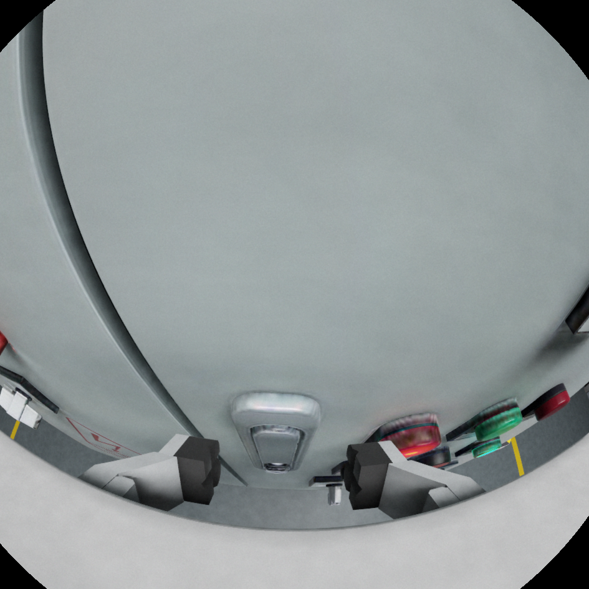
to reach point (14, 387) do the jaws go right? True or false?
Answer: false
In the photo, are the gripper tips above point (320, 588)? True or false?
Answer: true
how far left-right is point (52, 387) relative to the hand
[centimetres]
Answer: 14.3 to the left
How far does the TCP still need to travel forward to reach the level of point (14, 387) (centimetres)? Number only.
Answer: 4.0
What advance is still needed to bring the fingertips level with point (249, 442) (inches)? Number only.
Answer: 0.8
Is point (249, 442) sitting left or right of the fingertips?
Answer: left
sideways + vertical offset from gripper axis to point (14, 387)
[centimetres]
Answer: 22.2 to the left and 1.5 down
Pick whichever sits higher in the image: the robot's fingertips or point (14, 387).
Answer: point (14, 387)
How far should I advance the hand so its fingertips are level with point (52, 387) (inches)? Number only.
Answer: 1.1
